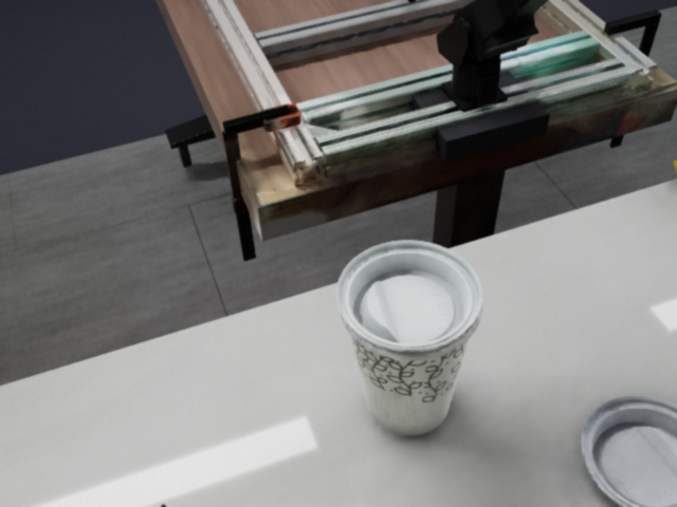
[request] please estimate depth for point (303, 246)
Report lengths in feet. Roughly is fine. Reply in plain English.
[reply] Along the camera's viewing axis, point (303, 246) is 6 ft out.
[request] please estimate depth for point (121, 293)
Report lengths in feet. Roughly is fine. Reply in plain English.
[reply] Along the camera's viewing axis, point (121, 293) is 6 ft out.
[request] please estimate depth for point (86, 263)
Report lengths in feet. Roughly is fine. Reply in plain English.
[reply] Along the camera's viewing axis, point (86, 263) is 6 ft out.
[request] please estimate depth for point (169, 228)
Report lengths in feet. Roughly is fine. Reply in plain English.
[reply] Along the camera's viewing axis, point (169, 228) is 6 ft out.
